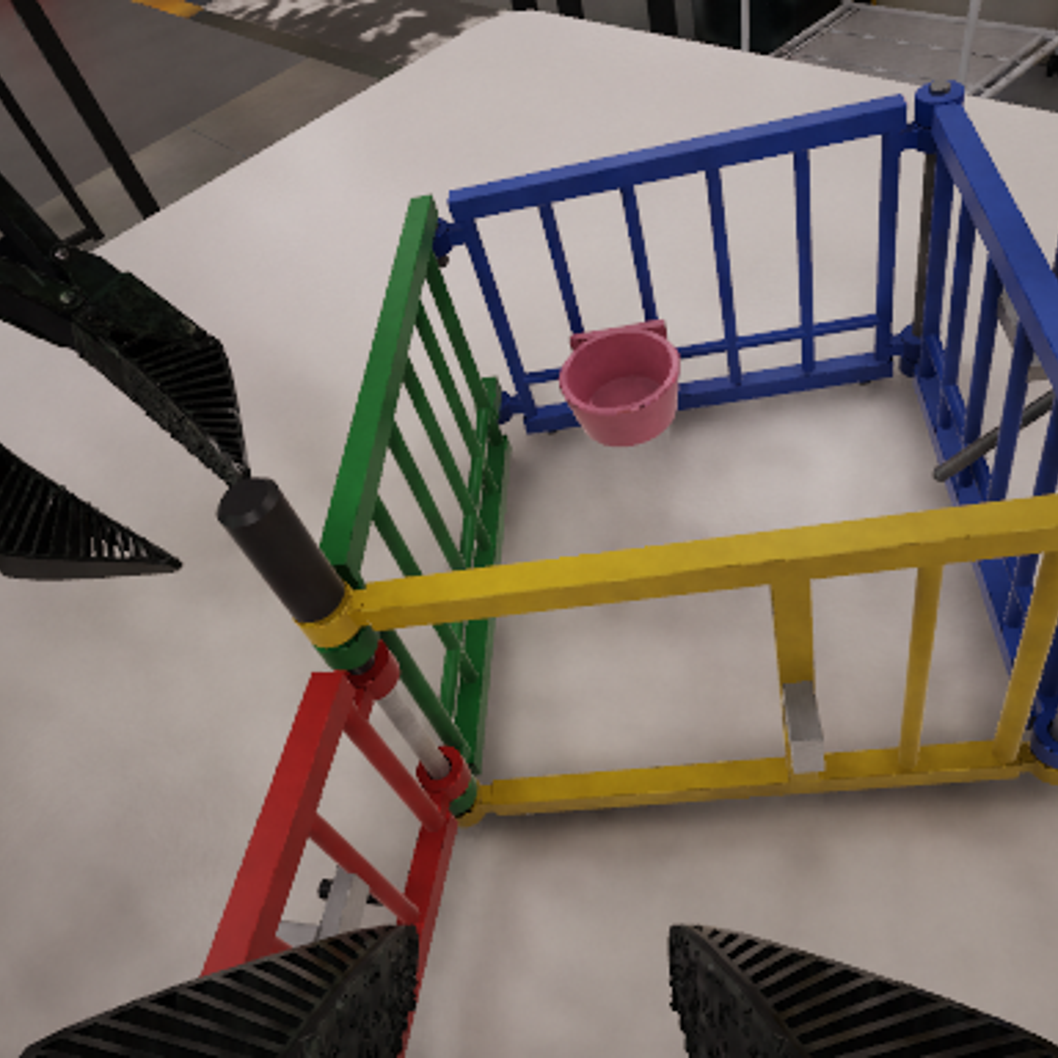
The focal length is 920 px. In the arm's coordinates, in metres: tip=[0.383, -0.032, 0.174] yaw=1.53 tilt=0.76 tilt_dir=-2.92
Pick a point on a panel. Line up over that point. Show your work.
Panel: at (422, 265)
Where the gripper would land: below the picture
Offset right in the picture ≈ -0.043 m
Offset up in the picture ≈ 0.216 m
Picture right, in the arm's axes = (cos(yaw), sin(yaw)) = (cos(1.53), sin(1.53)) = (0.041, 0.999)
Picture up, in the arm's axes = (-sin(yaw), cos(yaw)) = (-0.999, 0.041)
Move = offset right × picture right + offset up × picture up = -0.043 × (0.041, 0.999) + 0.216 × (-0.999, 0.041) = (-0.218, -0.034) m
Goal = tip + move = (0.383, -0.032) + (-0.218, -0.034) = (0.165, -0.066) m
Length of the move = √((-0.218)² + (-0.034)²) = 0.221 m
Already lined up (within 0.02 m)? 0.221 ≥ 0.02, so no
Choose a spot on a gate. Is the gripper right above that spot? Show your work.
Gate: at (604, 574)
Where the gripper would land: below the picture
Offset right in the picture ≈ 0.010 m
Offset up in the picture ≈ 0.077 m
Picture right, in the arm's axes = (cos(yaw), sin(yaw)) = (cos(1.53), sin(1.53)) = (0.041, 0.999)
Picture up, in the arm's axes = (-sin(yaw), cos(yaw)) = (-0.999, 0.041)
Move = offset right × picture right + offset up × picture up = 0.010 × (0.041, 0.999) + 0.077 × (-0.999, 0.041) = (-0.077, 0.013) m
Goal = tip + move = (0.383, -0.032) + (-0.077, 0.013) = (0.306, -0.019) m
Length of the move = √((-0.077)² + 0.013²) = 0.078 m
Lined up (within 0.02 m)? 0.078 ≥ 0.02, so no
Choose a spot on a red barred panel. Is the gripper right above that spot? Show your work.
Red barred panel: at (293, 781)
Where the gripper would land: below the picture
Offset right in the picture ≈ -0.059 m
Offset up in the picture ≈ 0.047 m
Picture right, in the arm's axes = (cos(yaw), sin(yaw)) = (cos(1.53), sin(1.53)) = (0.041, 0.999)
Picture up, in the arm's axes = (-sin(yaw), cos(yaw)) = (-0.999, 0.041)
Move = offset right × picture right + offset up × picture up = -0.059 × (0.041, 0.999) + 0.047 × (-0.999, 0.041) = (-0.049, -0.057) m
Goal = tip + move = (0.383, -0.032) + (-0.049, -0.057) = (0.334, -0.089) m
Length of the move = √((-0.049)² + (-0.057)²) = 0.075 m
Lined up (within 0.02 m)? 0.075 ≥ 0.02, so no
